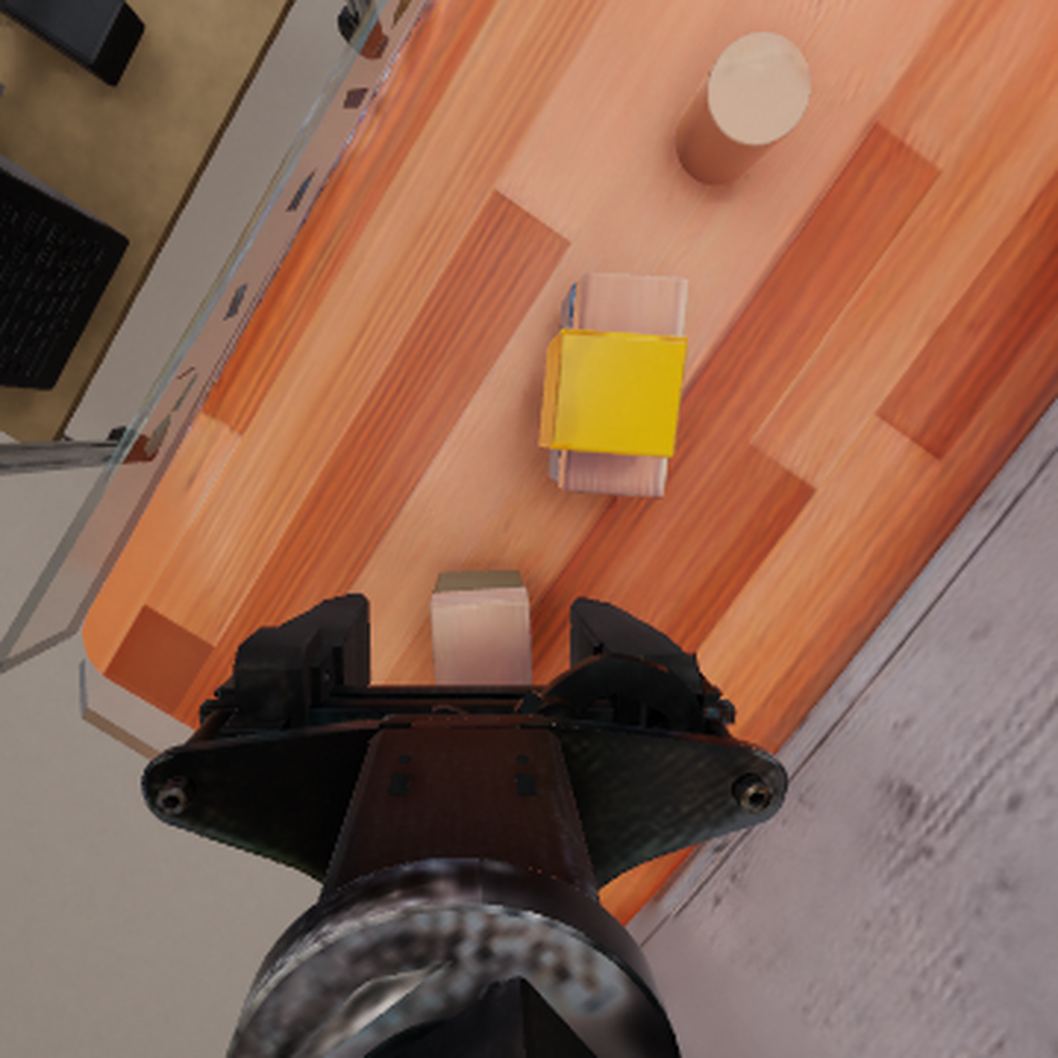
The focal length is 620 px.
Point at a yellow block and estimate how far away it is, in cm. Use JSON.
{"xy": [580, 389], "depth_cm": 14.3}
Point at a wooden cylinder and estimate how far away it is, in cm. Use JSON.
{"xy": [750, 89], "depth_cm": 17.2}
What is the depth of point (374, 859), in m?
0.067
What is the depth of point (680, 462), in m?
0.218
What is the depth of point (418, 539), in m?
0.224
